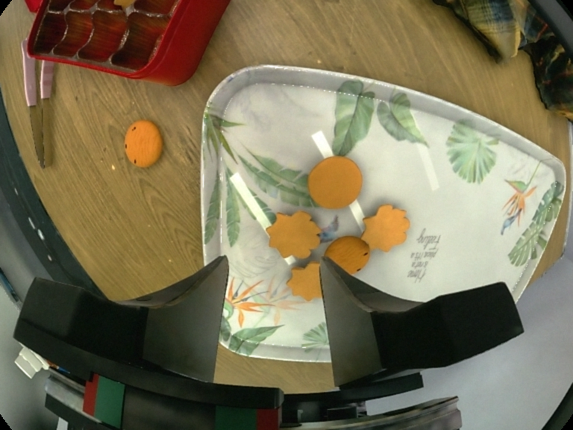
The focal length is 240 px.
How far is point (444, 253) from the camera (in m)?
0.22
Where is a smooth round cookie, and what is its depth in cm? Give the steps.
Pixel: (338, 178)
Endpoints: (307, 182), (362, 182)
Size in pixels = 362 - 307 = 55 px
Physical size ~ 4.3 cm
Distance = focal length * physical size / size in pixels = 240 * 4.3 / 55 = 18.8 cm
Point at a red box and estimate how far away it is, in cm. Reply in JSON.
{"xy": [204, 16], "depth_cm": 12.3}
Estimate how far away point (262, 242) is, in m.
0.21
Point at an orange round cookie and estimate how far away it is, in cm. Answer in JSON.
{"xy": [145, 140], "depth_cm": 17.6}
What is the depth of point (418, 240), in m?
0.21
